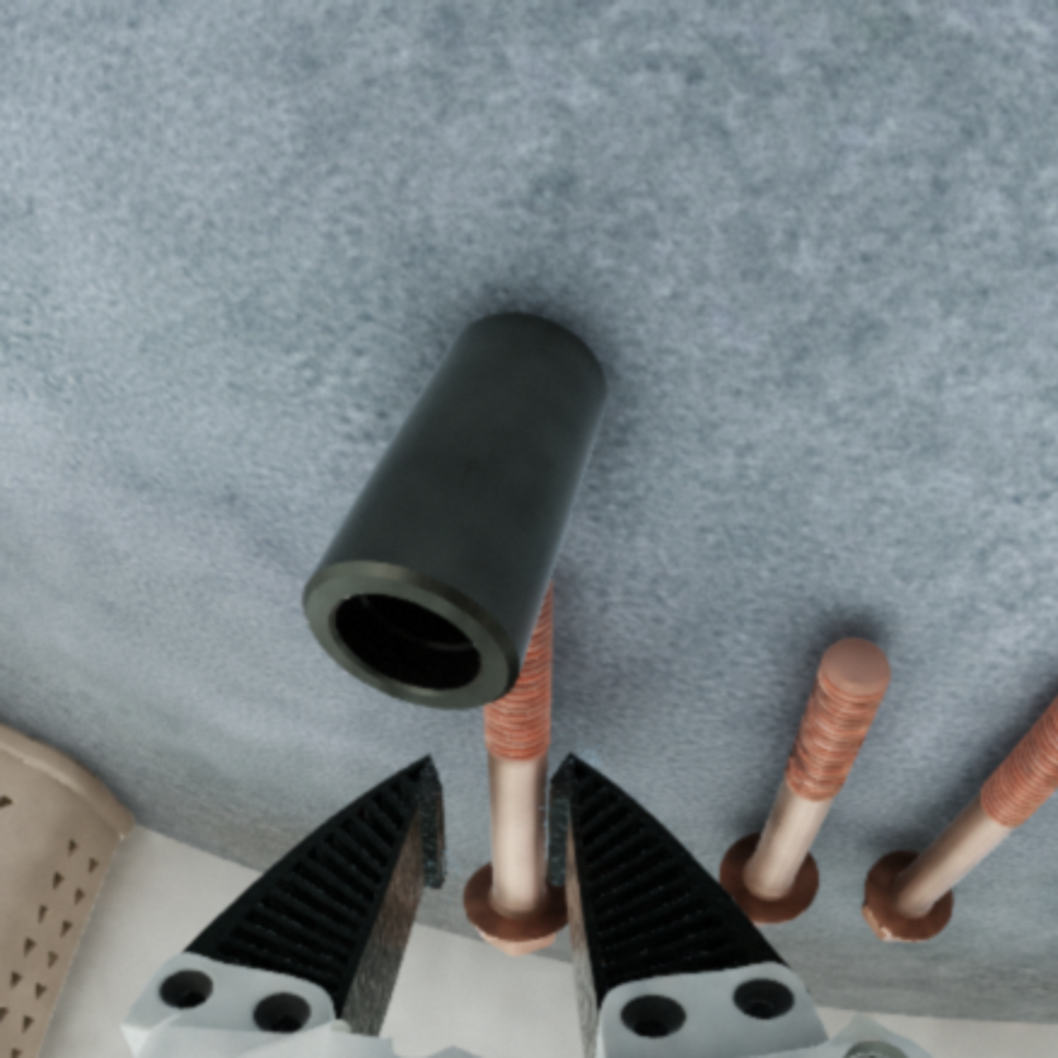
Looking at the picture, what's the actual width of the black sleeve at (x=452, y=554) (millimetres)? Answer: 17 millimetres.
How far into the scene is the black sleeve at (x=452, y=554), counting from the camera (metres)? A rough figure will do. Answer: 0.05 metres.
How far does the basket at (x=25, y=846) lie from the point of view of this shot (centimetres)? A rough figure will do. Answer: 23 centimetres.
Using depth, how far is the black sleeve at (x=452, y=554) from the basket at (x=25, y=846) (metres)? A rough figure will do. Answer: 0.27 metres.
